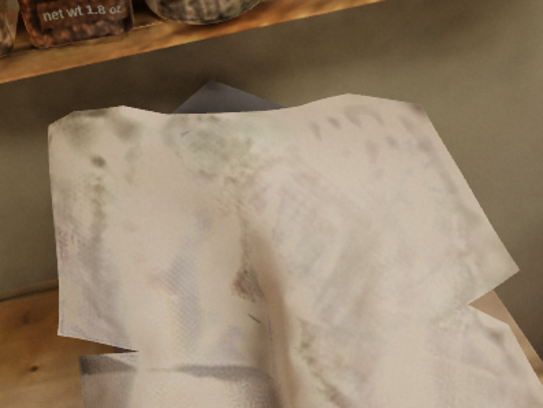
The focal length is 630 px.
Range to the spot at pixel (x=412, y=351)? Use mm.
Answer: Approx. 201 mm
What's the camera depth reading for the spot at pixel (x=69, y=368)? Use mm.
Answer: Approx. 357 mm
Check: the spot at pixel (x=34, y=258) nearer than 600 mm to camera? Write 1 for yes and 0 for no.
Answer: 1
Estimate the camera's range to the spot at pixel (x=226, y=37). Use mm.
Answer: Approx. 322 mm
